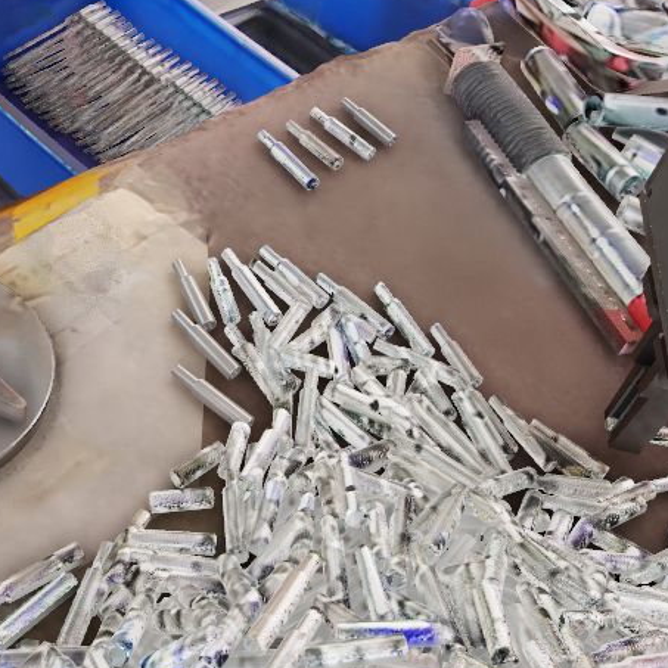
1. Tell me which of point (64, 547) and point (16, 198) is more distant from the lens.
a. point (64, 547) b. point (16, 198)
b
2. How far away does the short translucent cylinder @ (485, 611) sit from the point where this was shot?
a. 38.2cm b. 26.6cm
a
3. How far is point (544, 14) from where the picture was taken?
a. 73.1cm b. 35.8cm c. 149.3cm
a
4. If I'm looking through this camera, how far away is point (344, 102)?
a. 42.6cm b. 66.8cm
b
